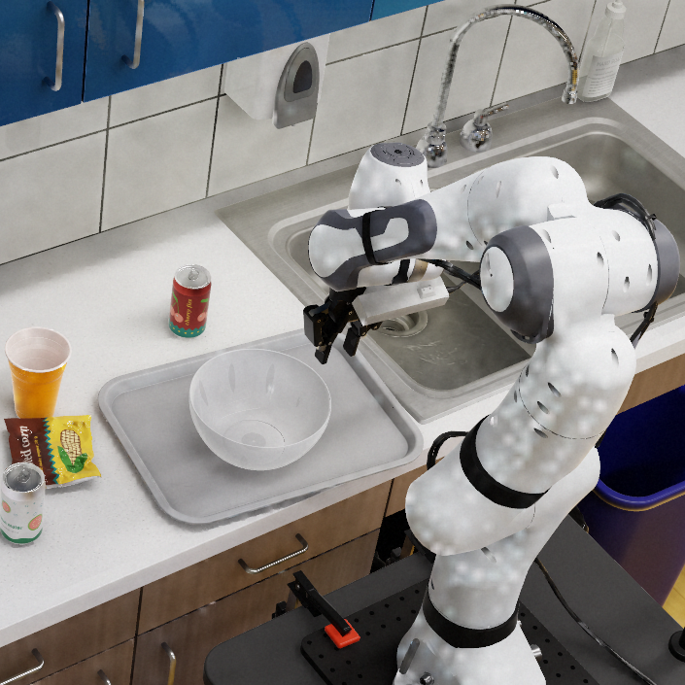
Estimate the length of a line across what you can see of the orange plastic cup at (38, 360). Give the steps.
True span ≈ 12.8 cm
Opposite edges: (38, 326), (38, 417)
Span in the image = 417 − 326 = 91 px
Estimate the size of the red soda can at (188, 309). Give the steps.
True span ≈ 11.3 cm
Opposite edges: (185, 338), (194, 264)
Span in the image = √((194 − 185)² + (338 − 264)²) = 75 px
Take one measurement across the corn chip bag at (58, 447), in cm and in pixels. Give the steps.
True span ≈ 11.5 cm
Opposite edges: (11, 456), (92, 442)
Span in the image = √((92 − 11)² + (456 − 442)²) = 82 px
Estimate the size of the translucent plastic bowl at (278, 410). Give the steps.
True span ≈ 20.4 cm
Opposite edges: (190, 409), (331, 409)
Span in the image = 331 − 190 = 141 px
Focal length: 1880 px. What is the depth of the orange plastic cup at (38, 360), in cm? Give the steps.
Distance = focal length × true span ÷ span in the image = 1880 × 12.8 ÷ 91 = 264.4 cm
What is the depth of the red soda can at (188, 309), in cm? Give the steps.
Distance = focal length × true span ÷ span in the image = 1880 × 11.3 ÷ 75 = 283.3 cm
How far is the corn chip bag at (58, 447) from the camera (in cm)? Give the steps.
Distance = focal length × true span ÷ span in the image = 1880 × 11.5 ÷ 82 = 263.7 cm
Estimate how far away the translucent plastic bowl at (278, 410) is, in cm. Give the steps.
Distance = focal length × true span ÷ span in the image = 1880 × 20.4 ÷ 141 = 272.0 cm
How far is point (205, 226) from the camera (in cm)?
301.3
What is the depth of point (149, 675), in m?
2.72
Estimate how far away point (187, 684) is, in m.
2.80
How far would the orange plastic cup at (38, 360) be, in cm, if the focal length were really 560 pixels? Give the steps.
Distance = focal length × true span ÷ span in the image = 560 × 12.8 ÷ 91 = 78.8 cm
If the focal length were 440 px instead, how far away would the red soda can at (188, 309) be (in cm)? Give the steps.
Distance = focal length × true span ÷ span in the image = 440 × 11.3 ÷ 75 = 66.3 cm
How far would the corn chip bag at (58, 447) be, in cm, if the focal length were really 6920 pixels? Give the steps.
Distance = focal length × true span ÷ span in the image = 6920 × 11.5 ÷ 82 = 970.5 cm
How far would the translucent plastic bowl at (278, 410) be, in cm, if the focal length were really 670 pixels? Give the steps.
Distance = focal length × true span ÷ span in the image = 670 × 20.4 ÷ 141 = 96.9 cm
